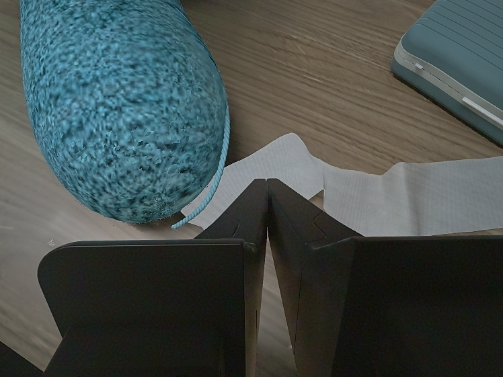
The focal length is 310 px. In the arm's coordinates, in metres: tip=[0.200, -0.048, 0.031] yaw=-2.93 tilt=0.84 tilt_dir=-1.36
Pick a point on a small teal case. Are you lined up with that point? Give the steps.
Small teal case: pixel (456, 42)
Going straight down, the gripper lands at: (258, 241)
Gap right in the picture ~ 0.140 m
Gap up in the picture ~ 0.126 m
Picture right, in the arm's axes = (cos(yaw), sin(yaw)) = (cos(-2.93), sin(-2.93)) = (-0.978, -0.210)
Picture up, in the arm's axes = (-sin(yaw), cos(yaw)) = (0.210, -0.978)
Move = gap right * picture right + gap up * picture up = 0.140 * (-0.978, -0.210) + 0.126 * (0.210, -0.978) = (-0.110, -0.153) m
New position = tip + move = (0.200, -0.048) + (-0.110, -0.153) = (0.090, -0.201) m
Distance to move = sqrt((-0.110)**2 + (-0.153)**2) = 0.188 m
Lined up (within 0.02 m)? 0.188 >= 0.02, so no
